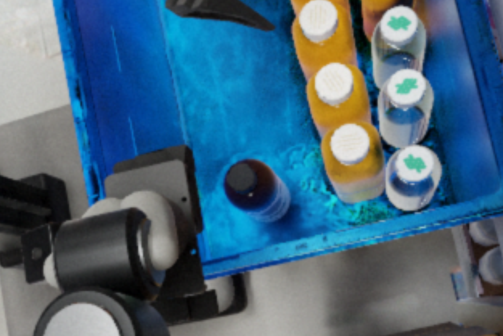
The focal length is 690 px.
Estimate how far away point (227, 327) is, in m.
1.436
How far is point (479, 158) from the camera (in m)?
0.681
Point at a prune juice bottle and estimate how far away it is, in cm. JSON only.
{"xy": [269, 190], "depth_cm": 82.2}
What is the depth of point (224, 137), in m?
1.005
